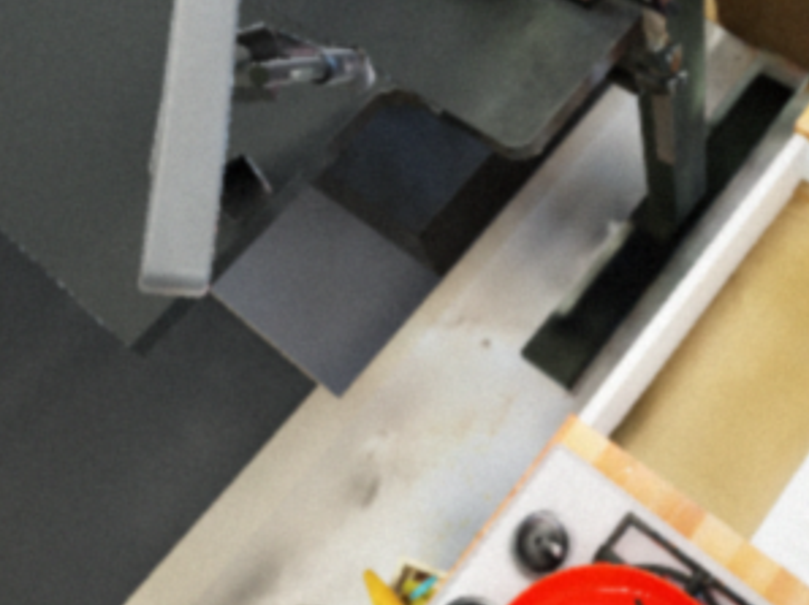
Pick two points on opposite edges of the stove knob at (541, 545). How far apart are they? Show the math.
True size ≈ 3.9 cm
Edge pixels: (515, 545), (569, 545)
Size in pixels = 569 - 515 = 54 px
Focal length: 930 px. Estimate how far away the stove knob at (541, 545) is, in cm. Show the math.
Depth = focal length · true size / size in pixels = 930 · 3.9 / 54 = 67.2 cm
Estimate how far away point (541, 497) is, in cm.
69.7
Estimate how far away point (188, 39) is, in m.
0.471
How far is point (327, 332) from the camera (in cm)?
144.7
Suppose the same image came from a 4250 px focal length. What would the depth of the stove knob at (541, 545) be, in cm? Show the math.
Depth = focal length · true size / size in pixels = 4250 · 3.9 / 54 = 306.9 cm
